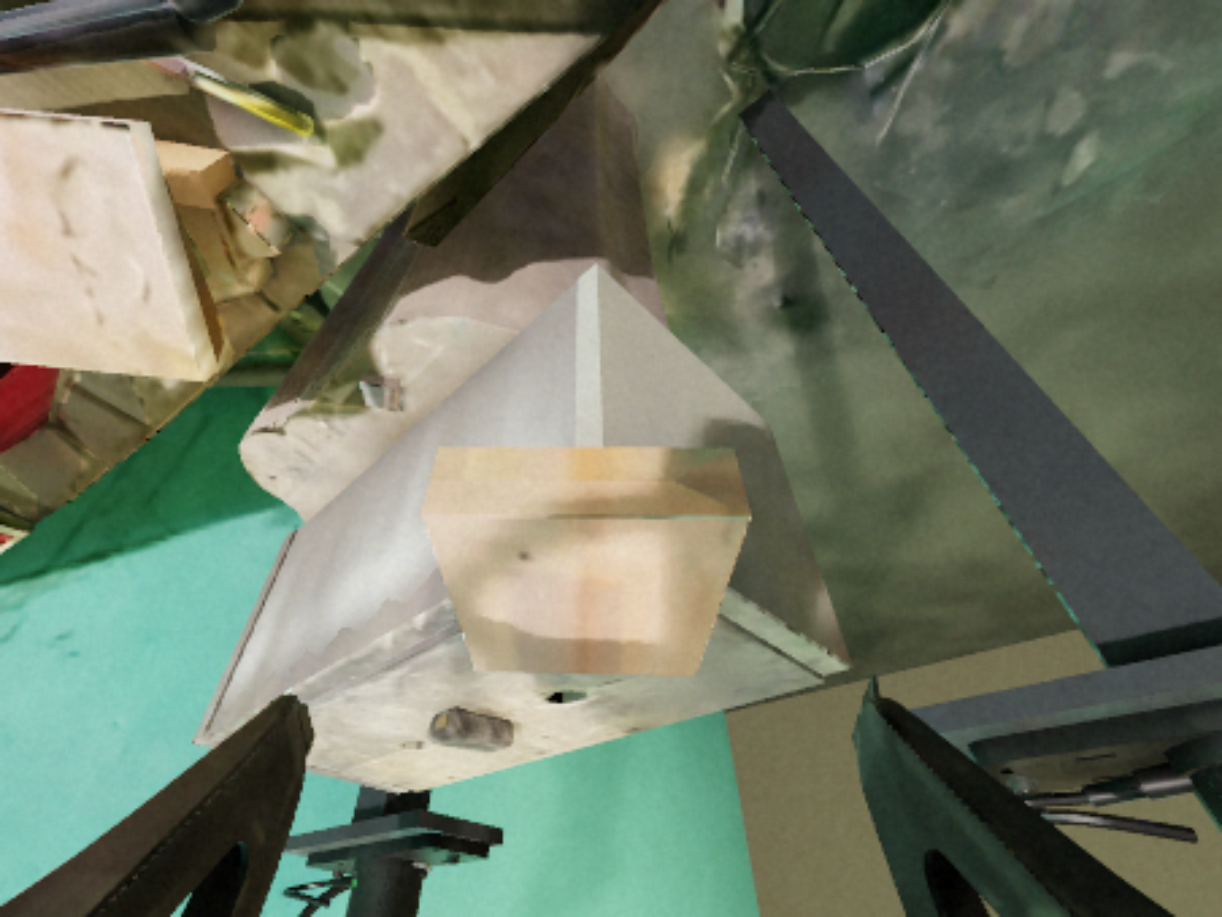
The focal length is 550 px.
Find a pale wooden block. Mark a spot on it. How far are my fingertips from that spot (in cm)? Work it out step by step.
Where the fingertips would meet: at (580, 722), depth ≈ 9.4 cm
Pale wooden block: at (604, 528), depth ≈ 12.4 cm
Ahead = object depth - fingertip depth = 12.4 - 9.4 = 3.0 cm
Right of the fingertips ≈ 0.6 cm
Down from the fingertips ≈ -2.7 cm
Straight-line distance = √(ahead² + right² + down²) = √(3.0² + 0.6² + (-2.7)²) = 4.1 cm
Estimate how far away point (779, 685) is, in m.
0.24
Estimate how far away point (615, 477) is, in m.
0.13
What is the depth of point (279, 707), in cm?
8.8
